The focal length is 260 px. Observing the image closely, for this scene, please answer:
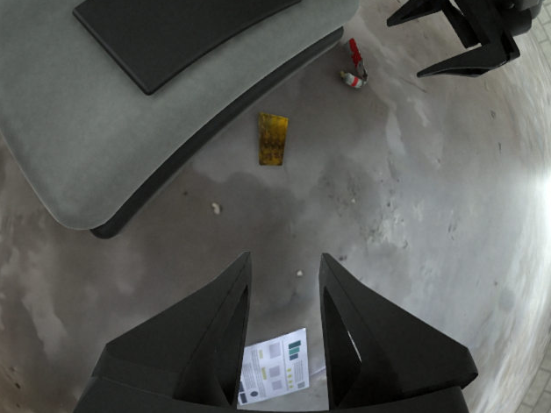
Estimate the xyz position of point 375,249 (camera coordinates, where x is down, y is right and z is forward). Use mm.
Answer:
(84, 195, 468)

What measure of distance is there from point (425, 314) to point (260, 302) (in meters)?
0.425

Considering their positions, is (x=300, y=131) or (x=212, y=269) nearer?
(x=212, y=269)

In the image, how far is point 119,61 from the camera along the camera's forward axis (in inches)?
6.37

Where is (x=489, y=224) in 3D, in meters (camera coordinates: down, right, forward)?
(0.060, 0.687, 0.625)

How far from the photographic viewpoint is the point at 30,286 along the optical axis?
0.900 ft

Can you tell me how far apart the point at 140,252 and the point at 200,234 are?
3.79 inches

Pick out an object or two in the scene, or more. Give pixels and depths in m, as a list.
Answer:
- printed card (283, 361): 0.403 m
- thin rectangular panel (275, 132): 0.408 m

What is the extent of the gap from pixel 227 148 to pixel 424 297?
543 mm

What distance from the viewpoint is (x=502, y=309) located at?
2.264 feet

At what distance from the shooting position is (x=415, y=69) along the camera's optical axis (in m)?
0.530

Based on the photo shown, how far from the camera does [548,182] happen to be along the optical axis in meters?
0.970

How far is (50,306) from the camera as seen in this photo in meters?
0.286

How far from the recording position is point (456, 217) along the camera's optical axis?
1.832ft

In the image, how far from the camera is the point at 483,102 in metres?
0.653

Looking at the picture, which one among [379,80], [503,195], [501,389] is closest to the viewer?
[379,80]

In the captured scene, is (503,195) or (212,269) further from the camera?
(503,195)

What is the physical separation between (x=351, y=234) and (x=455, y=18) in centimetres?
37.7
